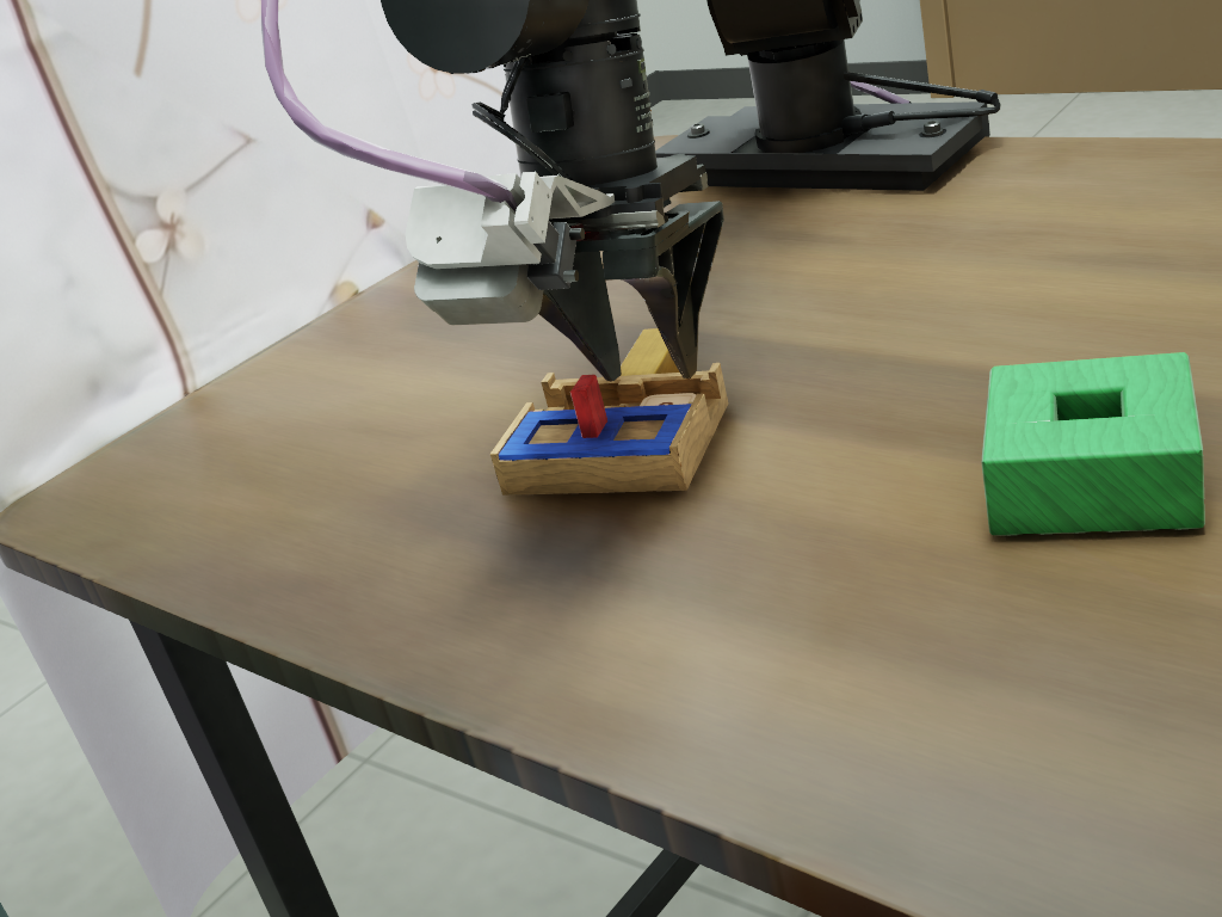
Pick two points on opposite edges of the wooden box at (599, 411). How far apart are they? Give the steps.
Actual span ~ 9.8 cm
Edges: (519, 413), (726, 408)
Span in pixels = sqrt((726 - 519)**2 + (413 - 408)**2) = 207 px
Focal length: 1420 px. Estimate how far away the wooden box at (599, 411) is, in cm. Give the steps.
Depth = focal length * actual span / span in pixels = 1420 * 9.8 / 207 = 67.2 cm
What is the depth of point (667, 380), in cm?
68.1
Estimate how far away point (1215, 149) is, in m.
0.824
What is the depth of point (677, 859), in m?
1.213
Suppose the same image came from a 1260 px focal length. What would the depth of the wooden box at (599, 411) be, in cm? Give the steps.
Depth = focal length * actual span / span in pixels = 1260 * 9.8 / 207 = 59.7 cm
